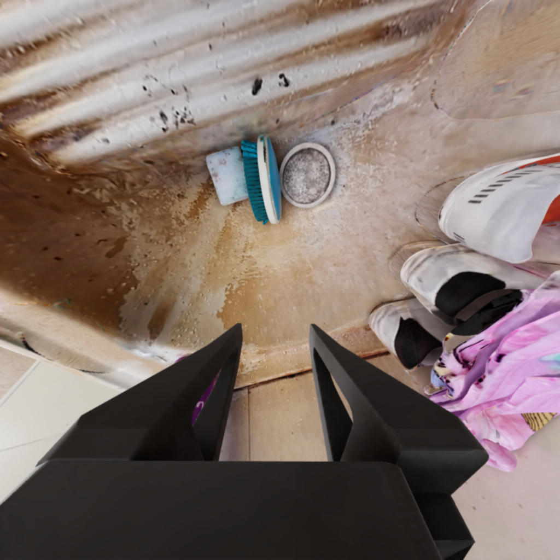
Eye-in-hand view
How far from the camera would you say the spot at pixel (x=555, y=143) is, in meters? Leave out the unit.
=> 0.13
Taking 0.7 m as the threshold, is the blue oval scrubbing brush at (x=261, y=198) beyond it from the camera? Yes or no?
=> no
What's the distance to the spot at pixel (x=288, y=175) from the camera position, in meters? Leave out the unit.
=> 0.30
